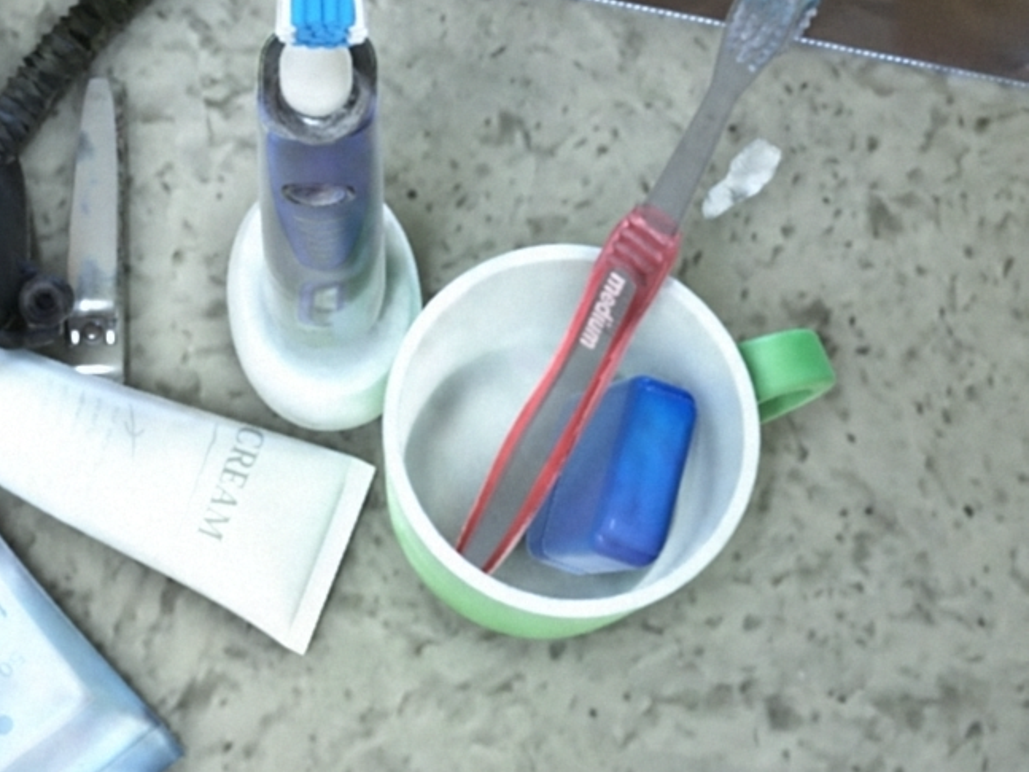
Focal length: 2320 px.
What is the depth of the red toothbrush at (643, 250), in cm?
45.7
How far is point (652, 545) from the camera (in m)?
0.49
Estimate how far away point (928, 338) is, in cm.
56.0
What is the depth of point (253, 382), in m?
0.56
